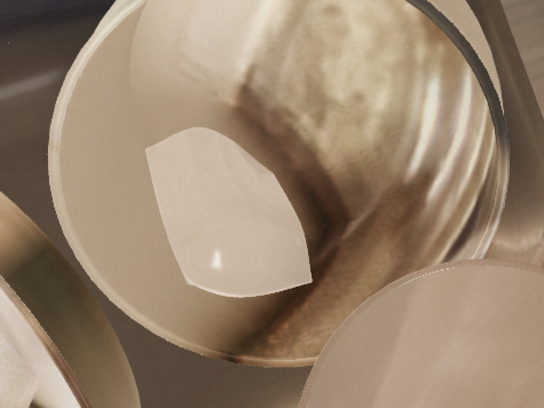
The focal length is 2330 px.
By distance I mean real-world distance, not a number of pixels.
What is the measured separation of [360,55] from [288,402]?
0.170m

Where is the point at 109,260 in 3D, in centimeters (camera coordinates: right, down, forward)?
(-6.5, 2.3, 93.0)

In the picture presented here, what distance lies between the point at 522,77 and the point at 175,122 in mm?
151

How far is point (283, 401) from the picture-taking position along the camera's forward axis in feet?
3.433

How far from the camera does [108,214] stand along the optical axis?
0.952 m

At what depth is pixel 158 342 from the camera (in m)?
1.044

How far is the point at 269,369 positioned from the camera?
3.438ft

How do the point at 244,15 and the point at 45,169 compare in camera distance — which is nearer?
the point at 244,15

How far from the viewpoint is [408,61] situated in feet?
3.196

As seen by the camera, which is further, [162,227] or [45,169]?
[45,169]

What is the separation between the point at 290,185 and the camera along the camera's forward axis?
1.001 m

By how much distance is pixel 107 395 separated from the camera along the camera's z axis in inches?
33.91

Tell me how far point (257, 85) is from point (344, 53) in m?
0.040

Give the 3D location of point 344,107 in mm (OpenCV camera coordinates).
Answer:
(30, -41, 985)

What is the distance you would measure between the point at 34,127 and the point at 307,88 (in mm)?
141

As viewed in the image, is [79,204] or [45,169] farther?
[45,169]

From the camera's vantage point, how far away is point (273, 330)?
945mm

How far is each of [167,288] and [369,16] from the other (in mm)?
140

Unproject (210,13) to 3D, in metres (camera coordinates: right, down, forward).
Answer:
(-0.026, -0.080, 0.973)

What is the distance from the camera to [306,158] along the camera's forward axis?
3.267 feet

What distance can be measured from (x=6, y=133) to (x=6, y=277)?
219 millimetres
